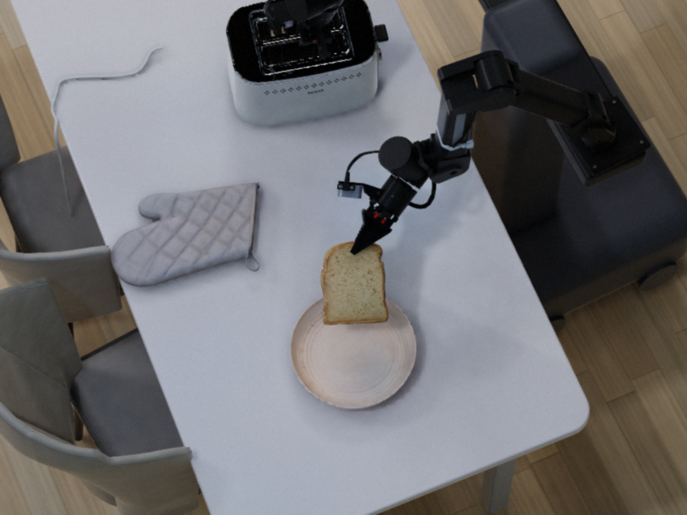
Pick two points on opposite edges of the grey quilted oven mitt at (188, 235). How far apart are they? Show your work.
True size ≈ 25.7 cm
Edges: (114, 244), (253, 228)
Size in pixels = √((253 − 114)² + (244 − 228)²) = 140 px
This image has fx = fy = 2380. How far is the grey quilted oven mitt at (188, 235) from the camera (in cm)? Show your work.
Distance = focal length × true size / size in pixels = 2380 × 25.7 / 140 = 436.9 cm
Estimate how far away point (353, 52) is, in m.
4.444
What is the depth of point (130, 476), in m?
4.169
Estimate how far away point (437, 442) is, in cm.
425.9
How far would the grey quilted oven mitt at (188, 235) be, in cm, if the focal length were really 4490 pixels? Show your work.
Distance = focal length × true size / size in pixels = 4490 × 25.7 / 140 = 824.2 cm
